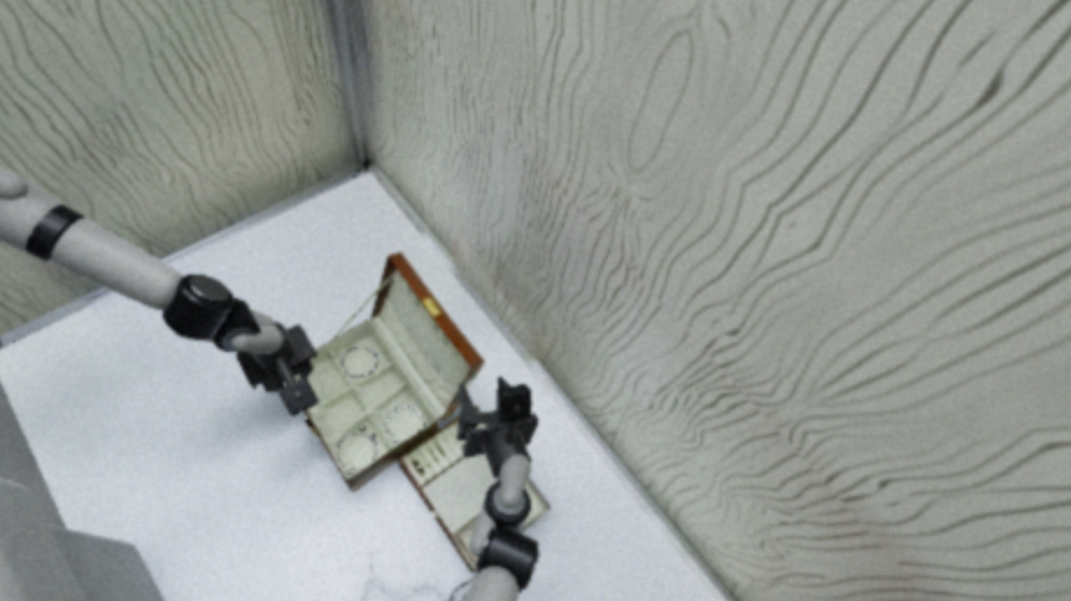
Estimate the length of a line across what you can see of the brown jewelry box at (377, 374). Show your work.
Physical size ≈ 25.0 cm
Opposite edges: (342, 327), (426, 437)
Size in the image = sqrt((426 - 342)^2 + (437 - 327)^2) = 138 px
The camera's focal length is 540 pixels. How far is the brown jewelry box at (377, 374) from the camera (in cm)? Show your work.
Depth = focal length * physical size / size in the image = 540 * 25.0 / 138 = 97.8 cm
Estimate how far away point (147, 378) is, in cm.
94.6
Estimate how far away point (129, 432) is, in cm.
90.1
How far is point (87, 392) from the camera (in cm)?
92.3
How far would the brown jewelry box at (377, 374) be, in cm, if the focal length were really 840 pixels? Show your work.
Depth = focal length * physical size / size in the image = 840 * 25.0 / 138 = 152.2 cm
